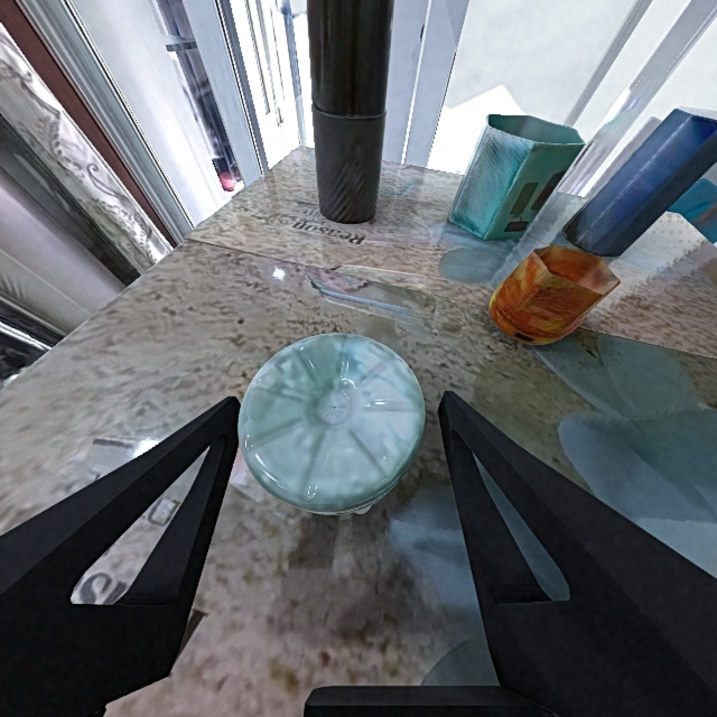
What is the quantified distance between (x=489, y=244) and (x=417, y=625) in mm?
348

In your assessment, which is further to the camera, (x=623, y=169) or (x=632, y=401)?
(x=623, y=169)

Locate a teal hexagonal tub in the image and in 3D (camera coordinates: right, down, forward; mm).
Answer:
[485,195], at (147, -188, 253)

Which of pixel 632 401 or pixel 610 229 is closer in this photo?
pixel 632 401

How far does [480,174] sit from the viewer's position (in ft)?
0.81

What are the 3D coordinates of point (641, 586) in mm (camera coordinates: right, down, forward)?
(42, 34, 32)

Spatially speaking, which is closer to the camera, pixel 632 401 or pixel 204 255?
pixel 632 401

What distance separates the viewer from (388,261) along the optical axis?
0.24 metres

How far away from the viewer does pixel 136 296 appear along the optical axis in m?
0.20

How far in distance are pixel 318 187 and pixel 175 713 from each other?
0.39 metres

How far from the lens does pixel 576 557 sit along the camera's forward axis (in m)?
0.04

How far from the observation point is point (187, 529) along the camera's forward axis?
74 mm

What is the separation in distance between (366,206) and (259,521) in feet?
1.05

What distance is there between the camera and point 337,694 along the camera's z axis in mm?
55

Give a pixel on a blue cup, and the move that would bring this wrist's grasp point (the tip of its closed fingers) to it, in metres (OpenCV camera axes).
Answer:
[655, 176], offset (0.308, -0.203, 0.124)

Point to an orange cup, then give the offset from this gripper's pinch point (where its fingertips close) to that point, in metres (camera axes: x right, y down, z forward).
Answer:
[552, 283], offset (0.142, -0.071, 0.054)

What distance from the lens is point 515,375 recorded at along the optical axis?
17.7 centimetres

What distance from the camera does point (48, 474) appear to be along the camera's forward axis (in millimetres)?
124

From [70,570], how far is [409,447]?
75 millimetres

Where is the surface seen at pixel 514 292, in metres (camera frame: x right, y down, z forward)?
(0.126, -0.053, 0.177)

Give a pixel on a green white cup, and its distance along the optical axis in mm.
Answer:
(333, 438), 70 mm
